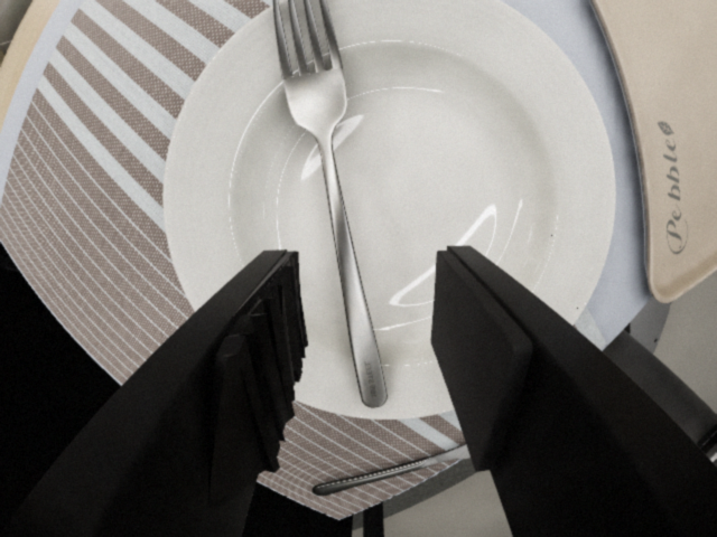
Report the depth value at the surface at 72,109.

About 5.3 inches from the camera.

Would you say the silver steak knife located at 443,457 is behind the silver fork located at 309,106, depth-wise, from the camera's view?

Yes

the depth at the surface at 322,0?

The camera is 3.5 inches from the surface at 322,0.

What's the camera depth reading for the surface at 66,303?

Around 7.2 inches.

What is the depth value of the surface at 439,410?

Roughly 6.1 inches from the viewpoint.

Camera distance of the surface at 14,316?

Somewhere near 24.9 inches.

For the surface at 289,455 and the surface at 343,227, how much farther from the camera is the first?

By about 4.1 inches.

